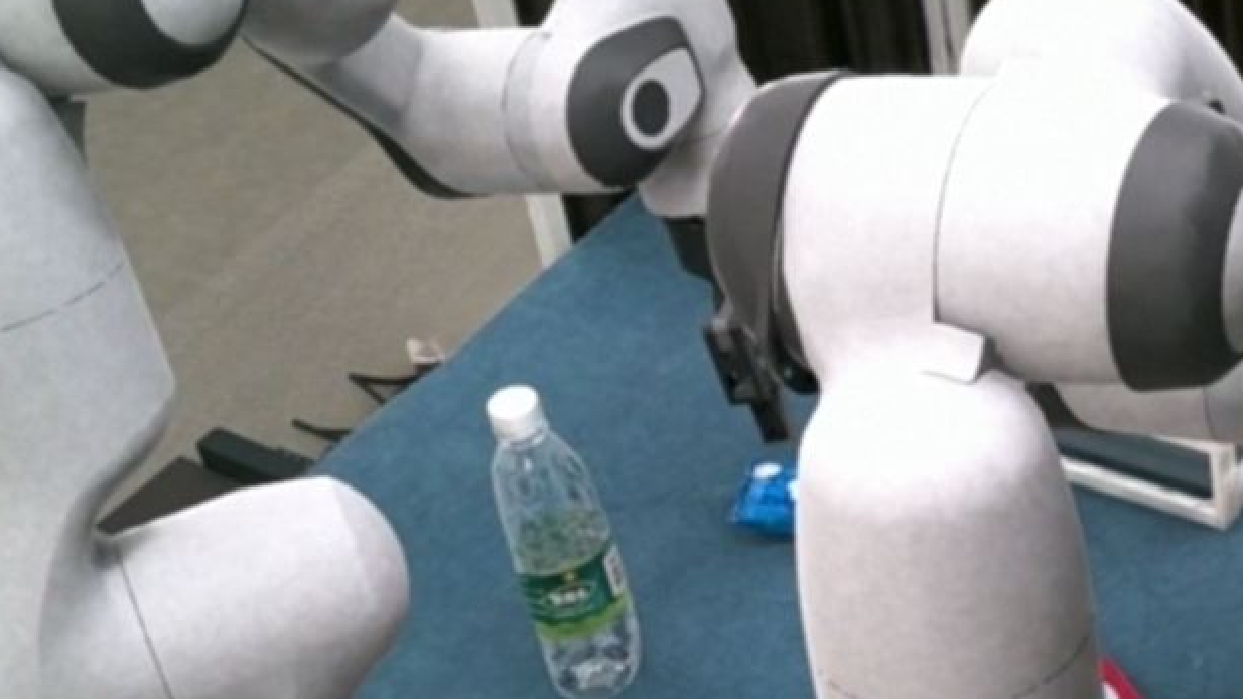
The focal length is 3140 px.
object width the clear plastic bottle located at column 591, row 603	0.2ft.
